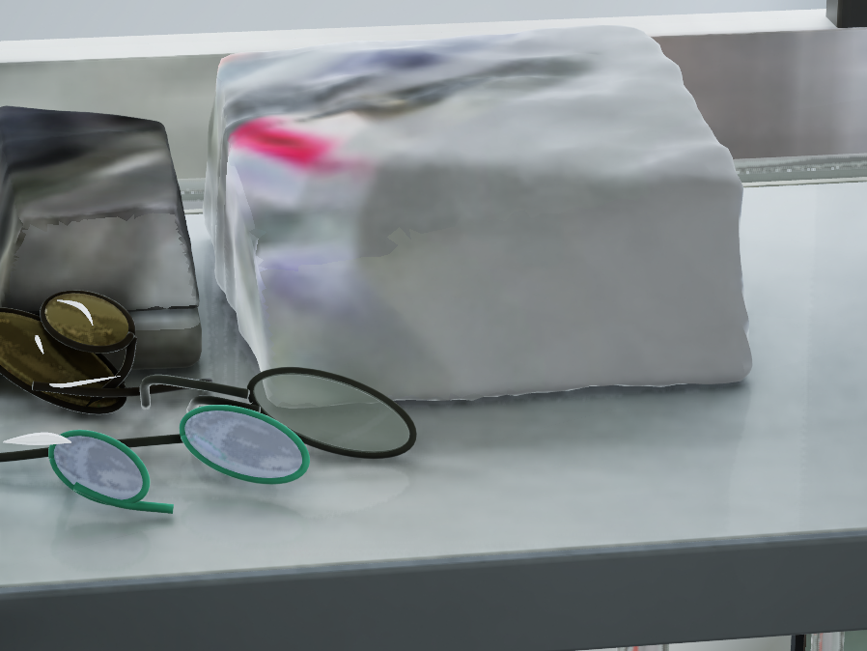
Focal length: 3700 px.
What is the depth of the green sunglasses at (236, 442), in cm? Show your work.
Actual span ≈ 6.8 cm
Endpoints: (180, 423), (308, 466)
Span in the image = √((308 - 180)² + (466 - 423)²) = 135 px
Distance = focal length · actual span / span in the image = 3700 · 6.8 / 135 = 186.4 cm
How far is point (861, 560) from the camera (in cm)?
173.7
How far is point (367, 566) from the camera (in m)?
1.693
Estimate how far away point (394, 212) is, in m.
1.874
